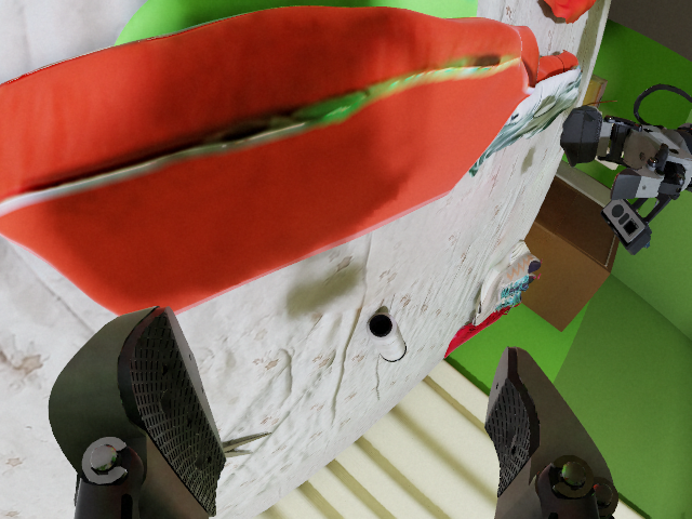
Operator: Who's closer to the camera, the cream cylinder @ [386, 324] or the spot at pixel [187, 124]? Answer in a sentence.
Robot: I'd say the spot at pixel [187, 124].
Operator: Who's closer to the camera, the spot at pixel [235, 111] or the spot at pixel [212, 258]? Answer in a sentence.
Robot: I'd say the spot at pixel [235, 111].
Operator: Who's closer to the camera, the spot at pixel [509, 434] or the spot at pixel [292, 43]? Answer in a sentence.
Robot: I'd say the spot at pixel [509, 434].
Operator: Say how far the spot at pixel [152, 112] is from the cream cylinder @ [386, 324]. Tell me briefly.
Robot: Roughly 38.5 centimeters.
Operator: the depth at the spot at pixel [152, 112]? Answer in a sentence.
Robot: That's 8.6 centimeters.
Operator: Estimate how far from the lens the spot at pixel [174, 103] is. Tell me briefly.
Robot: 8.7 centimeters.
